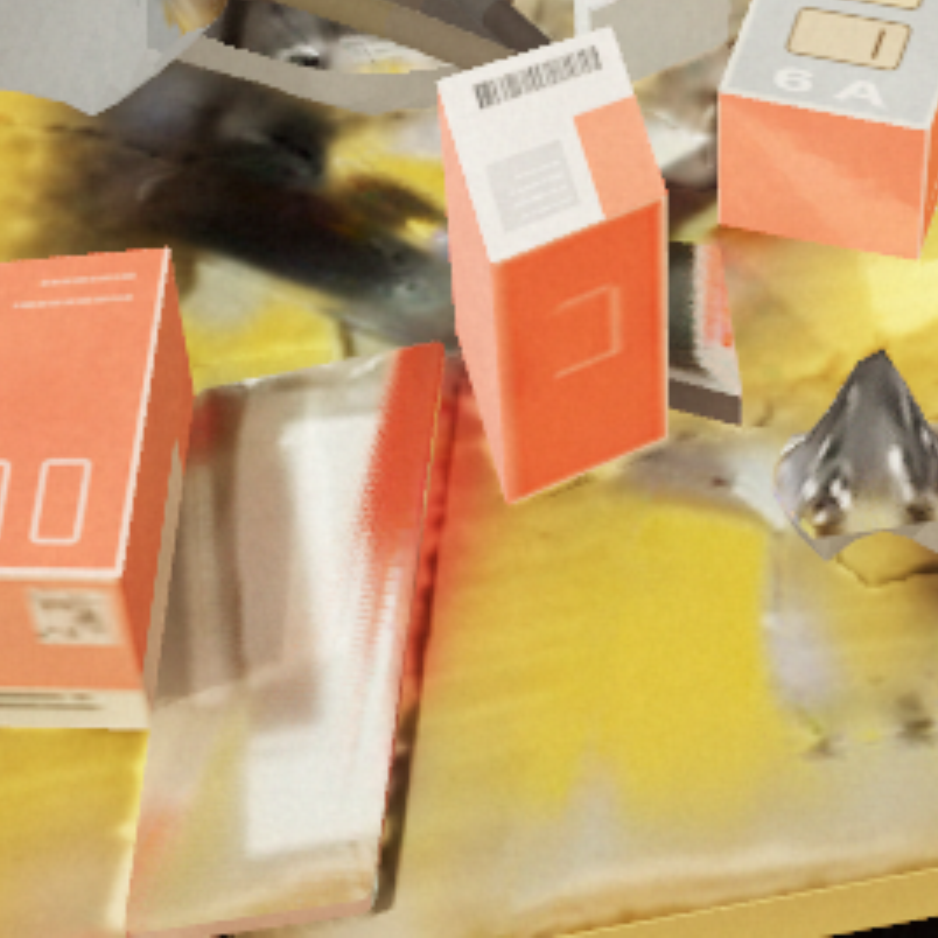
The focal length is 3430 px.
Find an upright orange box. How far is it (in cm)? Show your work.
Pixel: (530, 323)
Edge pixels: (543, 45), (577, 475)
Span in pixels = √((577 − 543)² + (475 − 45)²) = 431 px
Physical span ≈ 10.5 cm
Distance = focal length × physical span / span in pixels = 3430 × 10.5 / 431 = 83.6 cm
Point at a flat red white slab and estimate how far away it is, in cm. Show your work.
Pixel: (260, 663)
Edge pixels: (164, 624), (405, 656)
Span in pixels = √((405 − 164)² + (656 − 624)²) = 243 px
Physical span ≈ 5.6 cm
Distance = focal length × physical span / span in pixels = 3430 × 5.6 / 243 = 79.0 cm
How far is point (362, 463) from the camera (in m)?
0.817
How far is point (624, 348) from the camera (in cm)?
79.9
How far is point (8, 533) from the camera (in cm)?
73.7
